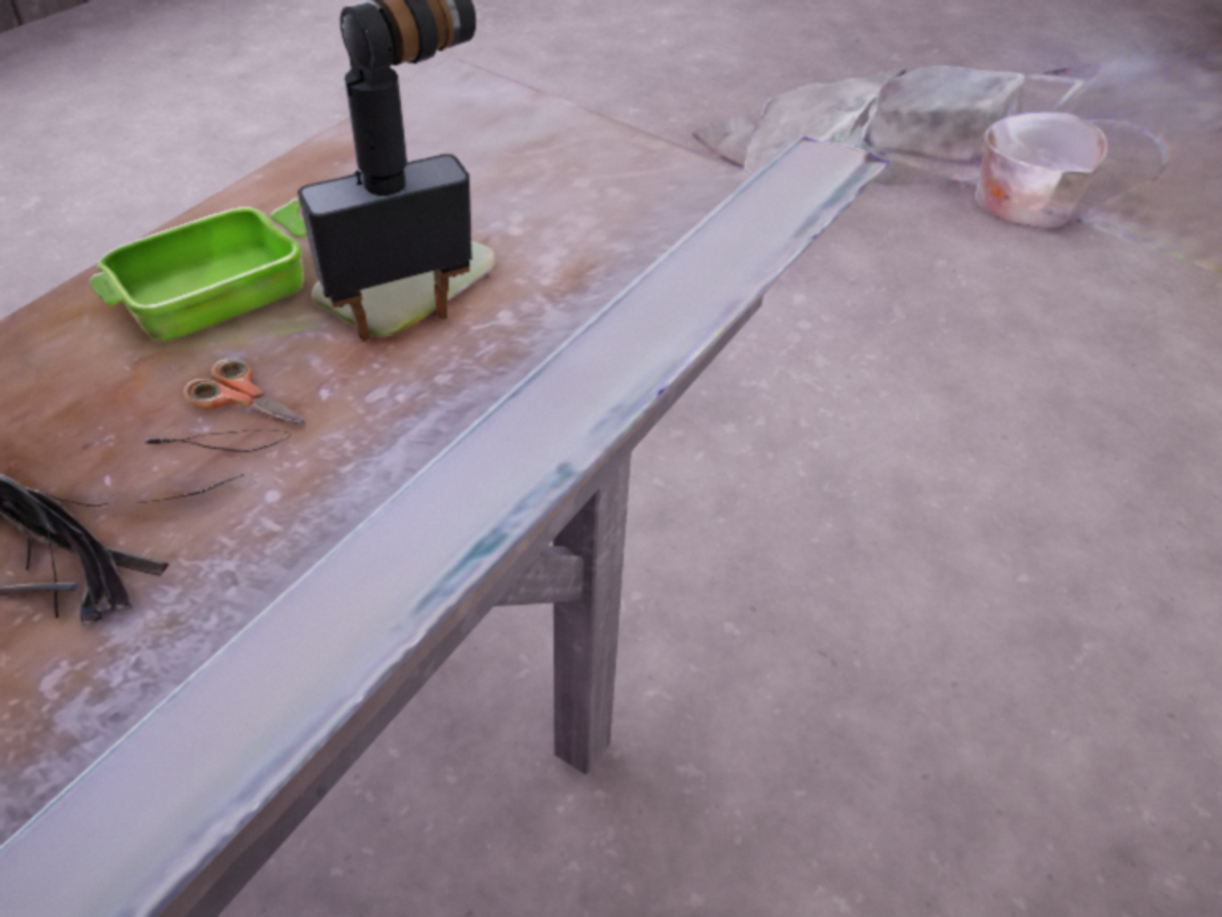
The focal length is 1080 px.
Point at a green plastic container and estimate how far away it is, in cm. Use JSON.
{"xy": [233, 273], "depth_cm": 109.3}
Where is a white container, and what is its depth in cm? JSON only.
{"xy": [1025, 175], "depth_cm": 253.8}
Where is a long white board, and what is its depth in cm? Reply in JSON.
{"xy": [225, 769], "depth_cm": 67.7}
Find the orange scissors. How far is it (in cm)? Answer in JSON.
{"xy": [237, 394], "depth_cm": 96.4}
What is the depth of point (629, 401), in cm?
92.5
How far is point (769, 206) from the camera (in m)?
1.139
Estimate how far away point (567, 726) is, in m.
1.548
